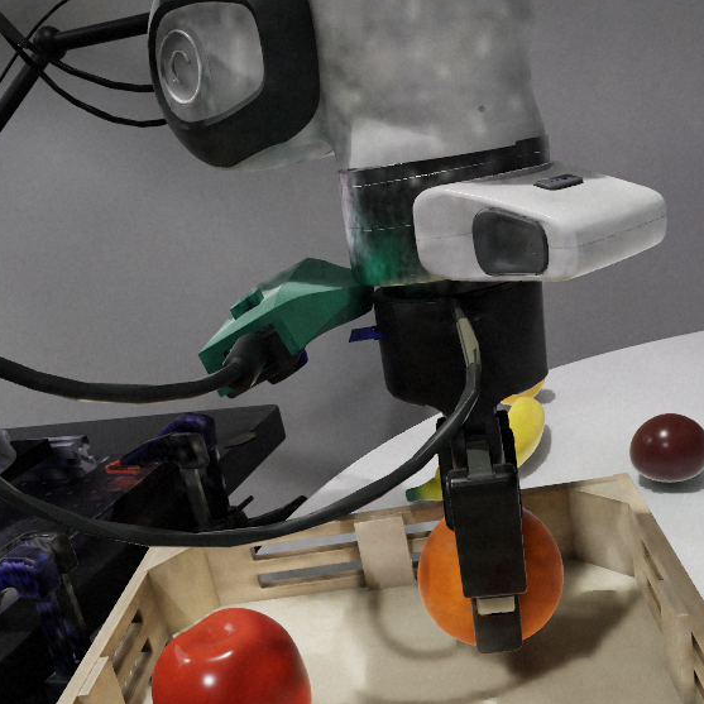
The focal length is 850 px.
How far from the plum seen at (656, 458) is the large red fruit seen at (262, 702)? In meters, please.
Somewhere around 0.339m.
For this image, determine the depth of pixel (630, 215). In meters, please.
I'd say 0.311m.
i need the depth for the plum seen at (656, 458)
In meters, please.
0.577m or so.
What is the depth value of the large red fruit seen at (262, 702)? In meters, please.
Maybe 0.359m.
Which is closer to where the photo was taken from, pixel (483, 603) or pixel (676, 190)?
Pixel (483, 603) is in front.
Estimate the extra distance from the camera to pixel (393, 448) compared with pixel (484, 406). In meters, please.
0.407m, approximately.
